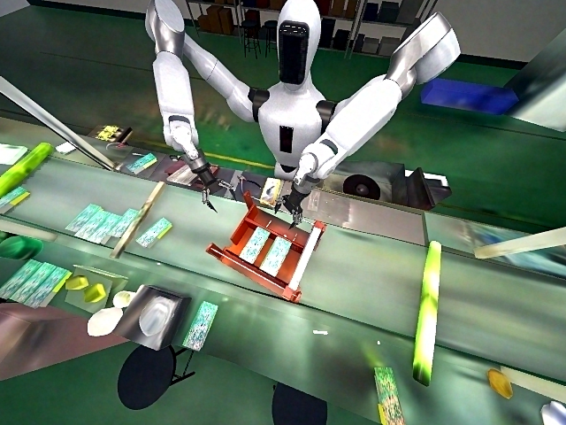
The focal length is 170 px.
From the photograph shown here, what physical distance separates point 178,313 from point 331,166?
2.649 ft

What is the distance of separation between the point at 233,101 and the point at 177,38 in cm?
23.4

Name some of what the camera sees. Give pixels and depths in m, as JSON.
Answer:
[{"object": "green board", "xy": [112, 218], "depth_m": 0.916}, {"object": "red rack", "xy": [293, 268], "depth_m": 0.818}, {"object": "lime green bar", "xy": [428, 341], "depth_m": 0.666}]

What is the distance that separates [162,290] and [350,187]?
122.0 cm

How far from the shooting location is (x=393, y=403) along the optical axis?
60.5 cm

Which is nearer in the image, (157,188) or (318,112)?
(318,112)

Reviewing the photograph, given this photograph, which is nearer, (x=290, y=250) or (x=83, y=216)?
(x=290, y=250)

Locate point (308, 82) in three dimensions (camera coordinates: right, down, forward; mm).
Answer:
(100, -513, 664)

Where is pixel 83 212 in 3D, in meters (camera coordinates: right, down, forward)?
(-1.103, -0.002, 0.927)

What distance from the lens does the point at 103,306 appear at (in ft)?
2.390

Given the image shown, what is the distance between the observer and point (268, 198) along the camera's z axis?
956mm

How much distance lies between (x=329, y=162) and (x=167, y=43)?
61.9 centimetres

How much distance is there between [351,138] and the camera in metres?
0.427

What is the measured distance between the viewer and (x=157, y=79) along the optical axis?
1.658 feet

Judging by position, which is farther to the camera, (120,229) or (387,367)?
(120,229)

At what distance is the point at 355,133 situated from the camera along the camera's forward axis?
16.66 inches

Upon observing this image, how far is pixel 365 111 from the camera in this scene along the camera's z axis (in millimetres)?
418

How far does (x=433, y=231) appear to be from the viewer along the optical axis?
913 millimetres
